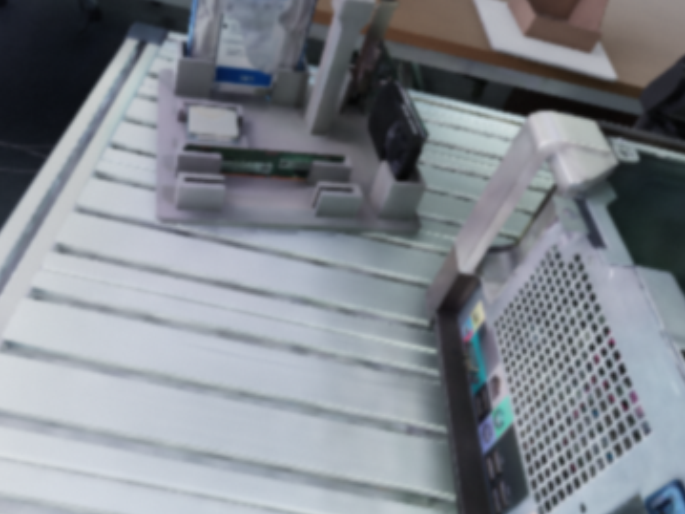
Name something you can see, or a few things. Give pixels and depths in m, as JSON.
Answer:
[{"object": "flat white rectangle", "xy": [500, 20], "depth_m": 1.102}, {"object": "open cardboard box", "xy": [546, 4], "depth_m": 1.167}, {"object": "gpu", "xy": [397, 128], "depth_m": 0.501}, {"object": "grey parts holder", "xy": [287, 205], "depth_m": 0.479}]

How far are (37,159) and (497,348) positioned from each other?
1.552 metres

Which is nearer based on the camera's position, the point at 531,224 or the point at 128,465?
the point at 128,465

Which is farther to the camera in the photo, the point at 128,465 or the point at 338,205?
the point at 338,205

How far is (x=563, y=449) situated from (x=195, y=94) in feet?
1.363

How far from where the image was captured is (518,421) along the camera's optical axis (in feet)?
1.112

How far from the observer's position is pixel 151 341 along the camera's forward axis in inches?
14.66

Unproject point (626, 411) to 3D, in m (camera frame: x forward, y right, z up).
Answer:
(0.260, 0.110, -0.058)

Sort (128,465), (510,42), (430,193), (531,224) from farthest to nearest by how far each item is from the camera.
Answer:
(510,42) > (430,193) > (531,224) > (128,465)

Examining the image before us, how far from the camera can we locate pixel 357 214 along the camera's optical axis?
0.497 metres

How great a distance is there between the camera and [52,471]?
309 millimetres

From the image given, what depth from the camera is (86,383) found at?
0.342 metres

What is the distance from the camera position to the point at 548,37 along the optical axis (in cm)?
107.4

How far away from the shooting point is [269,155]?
475mm

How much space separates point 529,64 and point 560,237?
2.647 ft

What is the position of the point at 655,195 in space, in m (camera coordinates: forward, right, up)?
(0.383, 0.188, 0.041)

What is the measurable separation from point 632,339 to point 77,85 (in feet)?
6.396

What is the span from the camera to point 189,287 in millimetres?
407
